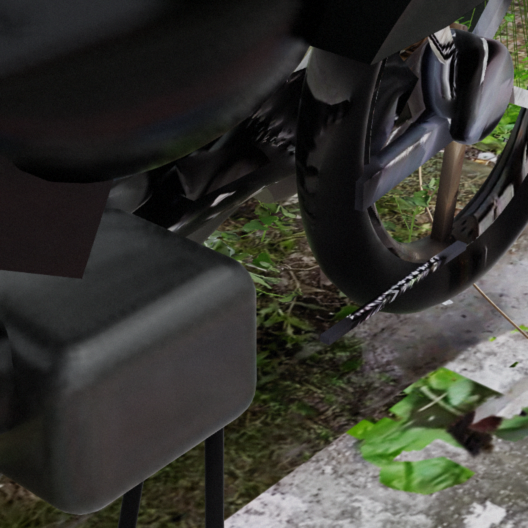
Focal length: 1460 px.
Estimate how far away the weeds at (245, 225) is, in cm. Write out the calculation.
Actual size: about 12.5 cm
Opposite edges: (211, 238), (288, 210)
Size in the image = sqrt((288 - 211)^2 + (238 - 210)^2) = 82 px
Depth = focal length * actual size / size in the image = 1460 * 12.5 / 82 = 222.6 cm
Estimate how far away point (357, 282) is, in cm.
167.7
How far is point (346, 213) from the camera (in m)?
1.59
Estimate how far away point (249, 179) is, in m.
1.63
